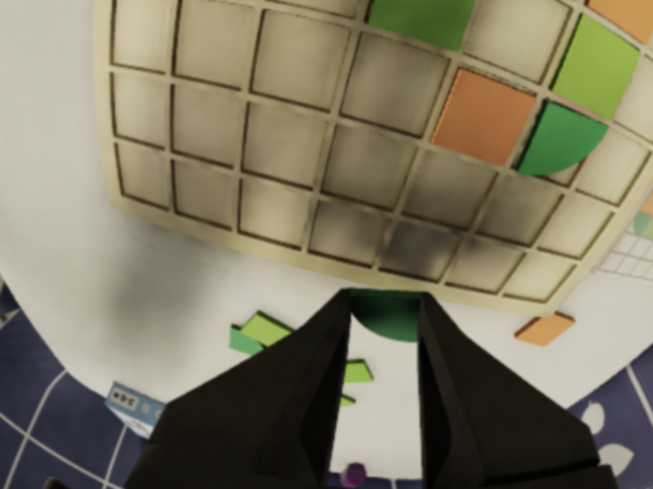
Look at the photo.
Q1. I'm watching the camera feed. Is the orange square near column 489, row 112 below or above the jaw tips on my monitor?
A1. The orange square near column 489, row 112 appears above the jaw tips in the photo.

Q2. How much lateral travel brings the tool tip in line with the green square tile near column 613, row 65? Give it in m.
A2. About 0.071 metres right.

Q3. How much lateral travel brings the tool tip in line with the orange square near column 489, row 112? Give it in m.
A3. About 0.030 metres right.

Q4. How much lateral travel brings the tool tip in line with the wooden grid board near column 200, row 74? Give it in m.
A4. About 0.061 metres left.

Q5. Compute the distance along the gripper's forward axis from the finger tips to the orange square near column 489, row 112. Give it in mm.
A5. Roughly 12 millimetres.

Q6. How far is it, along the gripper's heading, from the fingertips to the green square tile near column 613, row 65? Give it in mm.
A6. 10 millimetres forward.

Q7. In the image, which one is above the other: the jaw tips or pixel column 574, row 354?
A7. In the image, the jaw tips are above pixel column 574, row 354.

